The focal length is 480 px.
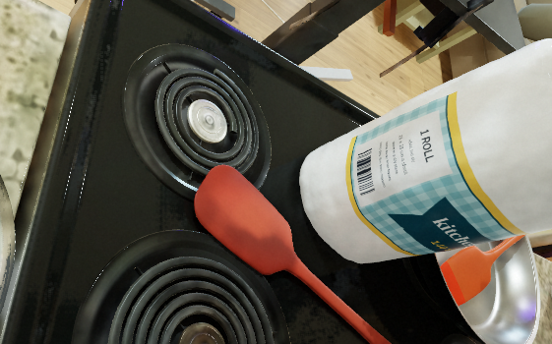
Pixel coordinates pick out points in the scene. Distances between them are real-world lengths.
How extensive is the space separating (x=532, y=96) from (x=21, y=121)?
1.455ft

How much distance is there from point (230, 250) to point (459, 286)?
1.307 ft

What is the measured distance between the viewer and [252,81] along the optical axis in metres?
0.593

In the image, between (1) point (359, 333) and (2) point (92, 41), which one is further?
(1) point (359, 333)

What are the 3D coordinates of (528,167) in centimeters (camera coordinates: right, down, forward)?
(20.1, -0.3, 40.3)

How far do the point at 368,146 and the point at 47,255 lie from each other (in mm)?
324

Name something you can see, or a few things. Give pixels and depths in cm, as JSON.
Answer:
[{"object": "red spatula", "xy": [230, 210], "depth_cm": 48.5}, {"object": "stove coil", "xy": [261, 338], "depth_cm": 46.0}]

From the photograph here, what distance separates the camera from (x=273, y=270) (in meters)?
0.501

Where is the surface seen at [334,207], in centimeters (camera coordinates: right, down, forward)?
(6.2, 4.0, 53.5)

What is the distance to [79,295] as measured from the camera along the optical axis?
36.7 cm

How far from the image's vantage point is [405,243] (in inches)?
20.48

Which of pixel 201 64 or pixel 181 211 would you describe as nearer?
pixel 181 211

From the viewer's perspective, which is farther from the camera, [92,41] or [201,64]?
[201,64]

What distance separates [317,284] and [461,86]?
9.89 inches

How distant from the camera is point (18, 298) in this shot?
33.0cm

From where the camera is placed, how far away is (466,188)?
0.437 metres

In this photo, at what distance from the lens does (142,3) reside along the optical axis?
51.3cm

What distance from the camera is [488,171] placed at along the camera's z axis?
1.379 feet
